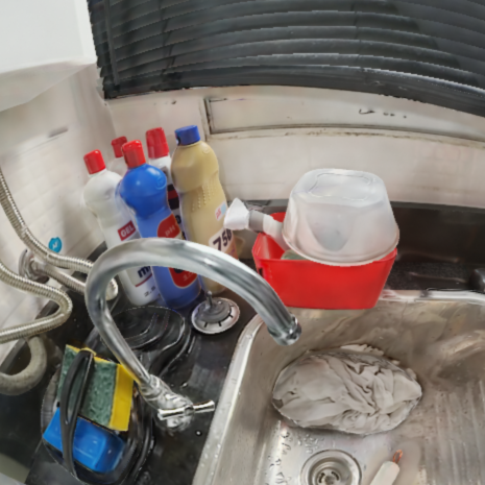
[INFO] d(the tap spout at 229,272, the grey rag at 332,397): 35.0 centimeters
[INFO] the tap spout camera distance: 14.7 centimeters
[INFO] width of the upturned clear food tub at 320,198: 13.4 centimeters
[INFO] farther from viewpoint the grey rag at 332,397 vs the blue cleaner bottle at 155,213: the grey rag
